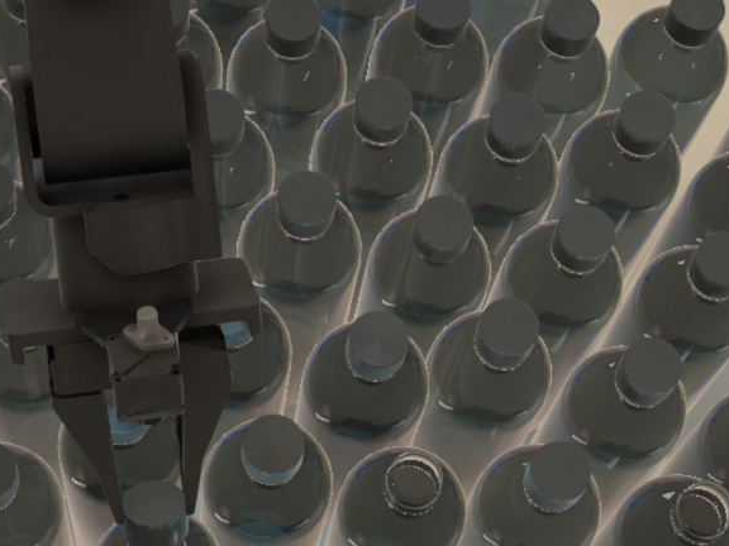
Give the 3D distance separating point (x=396, y=104) and point (x=442, y=243). Use cm. Leave out the unit.
Answer: 7.5
Point (x=324, y=201) vs point (x=203, y=349): is the first one nearer the camera?
Answer: no
Is point (x=184, y=286) nearer than 60 cm to the camera or not?
Answer: no
Need to know the nearer one: point (x=53, y=43) or point (x=442, y=243).
Answer: point (x=53, y=43)
Does point (x=396, y=104) appear closer to the camera than point (x=82, y=442) in this picture?
Answer: no
Using depth, how far is point (x=324, y=201) from point (x=203, y=349), in cm? Leave out the unit.
Answer: 14.9
Q: distance between point (x=53, y=43) and point (x=184, y=286), in cm? Leave out the unit.
Answer: 11.1
